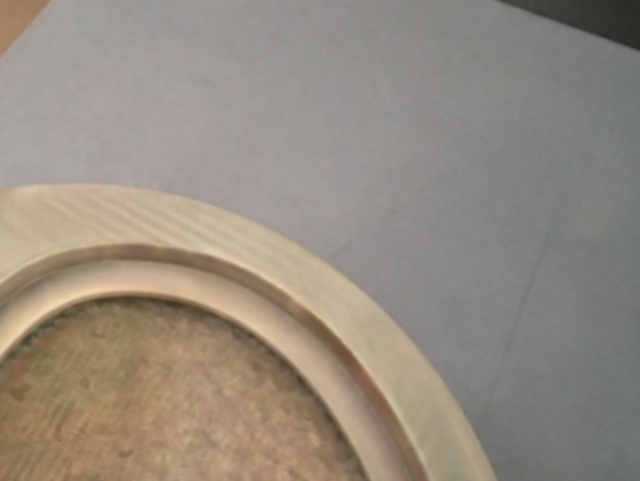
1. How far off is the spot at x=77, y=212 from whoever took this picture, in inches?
7.0 inches
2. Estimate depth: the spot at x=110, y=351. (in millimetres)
174 millimetres
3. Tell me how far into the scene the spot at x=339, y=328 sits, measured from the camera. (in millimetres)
174 millimetres
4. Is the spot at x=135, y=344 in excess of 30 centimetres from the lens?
no
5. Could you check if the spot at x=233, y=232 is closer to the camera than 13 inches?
yes
